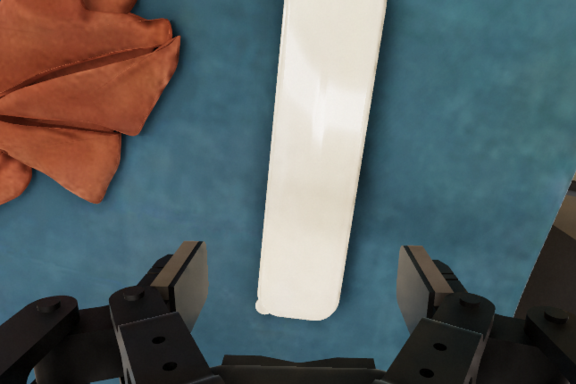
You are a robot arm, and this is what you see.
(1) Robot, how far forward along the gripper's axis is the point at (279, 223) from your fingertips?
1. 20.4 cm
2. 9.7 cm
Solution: 2
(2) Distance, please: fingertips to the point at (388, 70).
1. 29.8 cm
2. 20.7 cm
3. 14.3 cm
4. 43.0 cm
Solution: 3
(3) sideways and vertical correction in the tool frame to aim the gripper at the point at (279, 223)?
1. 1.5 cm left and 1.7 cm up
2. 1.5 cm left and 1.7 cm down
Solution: 2
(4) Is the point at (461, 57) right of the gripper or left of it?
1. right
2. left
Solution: 1
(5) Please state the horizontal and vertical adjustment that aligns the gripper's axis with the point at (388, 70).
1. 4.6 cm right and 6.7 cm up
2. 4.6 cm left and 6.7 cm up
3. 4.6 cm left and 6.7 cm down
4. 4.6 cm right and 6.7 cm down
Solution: 1
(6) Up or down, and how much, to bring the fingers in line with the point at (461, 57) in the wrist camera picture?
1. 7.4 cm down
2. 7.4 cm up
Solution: 2
